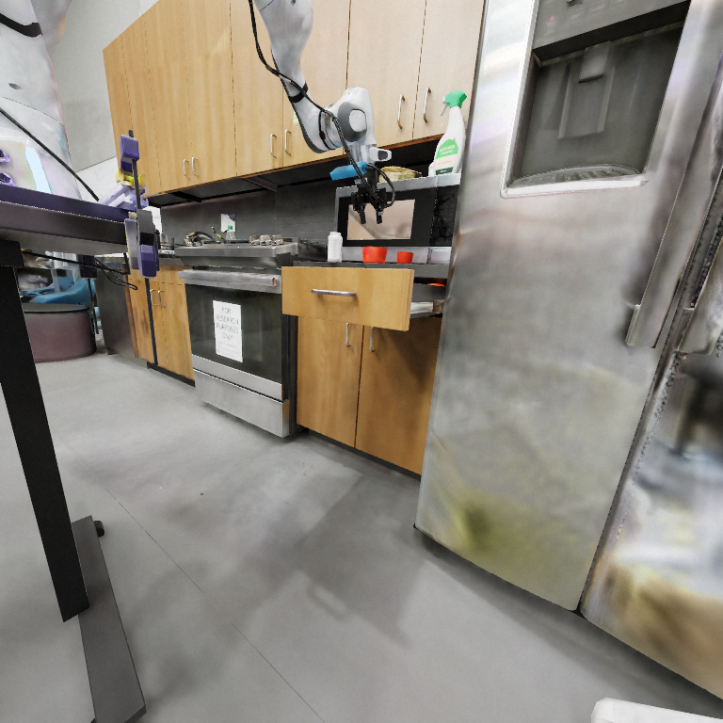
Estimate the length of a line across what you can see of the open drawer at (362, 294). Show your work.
Physical size ≈ 11.4 cm
Endpoints: (361, 324), (364, 268)
Size in pixels = √((364 − 361)² + (324 − 268)²) = 56 px
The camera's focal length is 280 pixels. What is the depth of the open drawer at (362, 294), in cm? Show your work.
Depth = focal length × physical size ÷ size in pixels = 280 × 11.4 ÷ 56 = 57.0 cm
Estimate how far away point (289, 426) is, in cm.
137.3
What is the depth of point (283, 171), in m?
1.67
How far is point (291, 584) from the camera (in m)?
0.74
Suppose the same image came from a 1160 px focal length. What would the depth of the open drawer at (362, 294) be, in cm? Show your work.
Depth = focal length × physical size ÷ size in pixels = 1160 × 11.4 ÷ 56 = 236.1 cm
